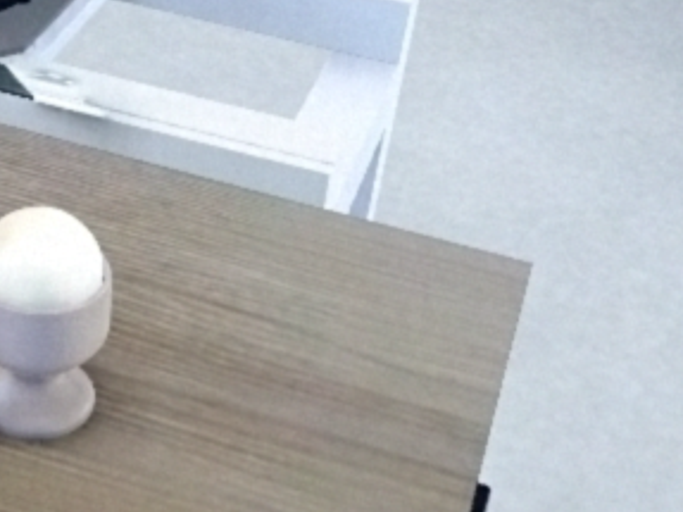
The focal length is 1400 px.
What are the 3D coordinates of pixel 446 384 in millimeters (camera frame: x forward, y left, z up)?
(529, -39, -48)

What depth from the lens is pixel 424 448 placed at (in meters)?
0.50

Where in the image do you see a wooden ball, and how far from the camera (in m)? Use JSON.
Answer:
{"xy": [20, 256], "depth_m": 0.432}

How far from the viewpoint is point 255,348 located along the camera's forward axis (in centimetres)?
52.8

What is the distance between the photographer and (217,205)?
1.977 feet

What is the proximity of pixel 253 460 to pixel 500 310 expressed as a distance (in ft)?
0.47

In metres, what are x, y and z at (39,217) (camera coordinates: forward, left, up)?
(0.440, 0.096, 0.012)

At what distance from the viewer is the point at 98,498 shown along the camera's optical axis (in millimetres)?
452

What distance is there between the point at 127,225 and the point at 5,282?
0.15 metres

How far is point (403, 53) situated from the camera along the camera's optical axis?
0.84 metres

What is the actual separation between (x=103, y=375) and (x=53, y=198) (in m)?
0.12

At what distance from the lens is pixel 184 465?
47.1cm

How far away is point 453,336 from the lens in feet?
1.82

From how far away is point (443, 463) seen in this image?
49.4 cm

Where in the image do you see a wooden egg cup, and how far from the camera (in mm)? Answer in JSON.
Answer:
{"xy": [44, 403], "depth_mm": 470}
